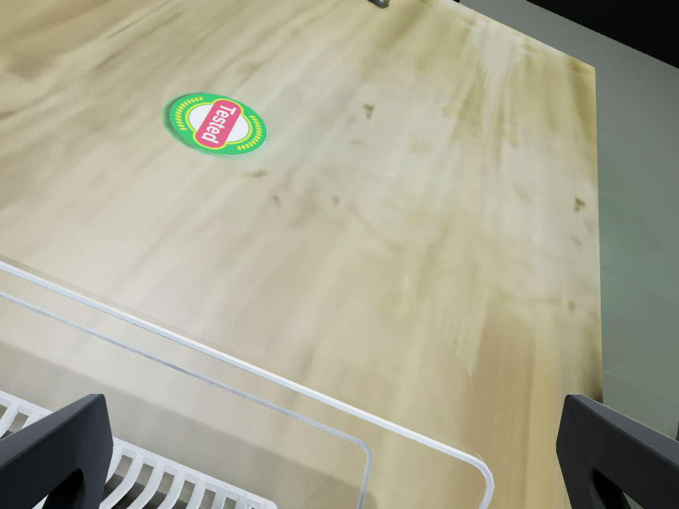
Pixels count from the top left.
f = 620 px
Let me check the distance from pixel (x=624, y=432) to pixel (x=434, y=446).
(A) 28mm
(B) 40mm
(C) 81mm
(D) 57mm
(B)
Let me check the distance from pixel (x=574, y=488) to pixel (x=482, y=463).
18mm
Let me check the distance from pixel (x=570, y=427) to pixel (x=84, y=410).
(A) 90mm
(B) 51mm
(A)
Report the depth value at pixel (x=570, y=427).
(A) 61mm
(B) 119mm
(B)
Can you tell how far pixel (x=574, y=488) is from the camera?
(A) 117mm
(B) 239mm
(A)
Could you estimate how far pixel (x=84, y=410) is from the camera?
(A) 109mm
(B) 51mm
(A)
